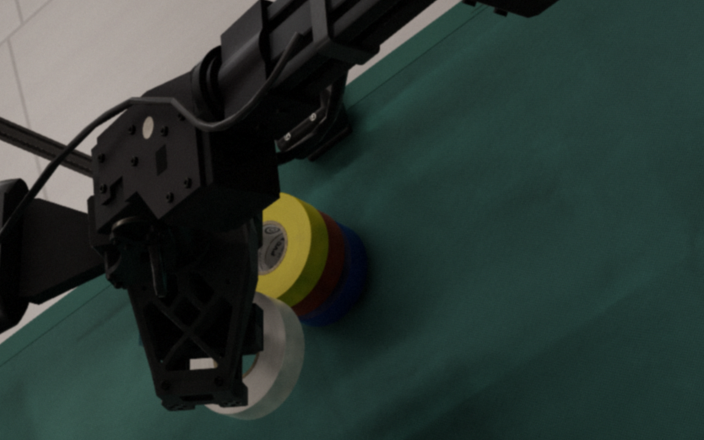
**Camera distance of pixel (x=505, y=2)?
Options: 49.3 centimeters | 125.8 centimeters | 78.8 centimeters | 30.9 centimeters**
49.3 centimeters

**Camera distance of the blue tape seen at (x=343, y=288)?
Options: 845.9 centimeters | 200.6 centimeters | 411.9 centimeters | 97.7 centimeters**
97.7 centimeters

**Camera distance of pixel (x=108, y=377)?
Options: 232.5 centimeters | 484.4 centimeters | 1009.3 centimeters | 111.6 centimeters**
111.6 centimeters

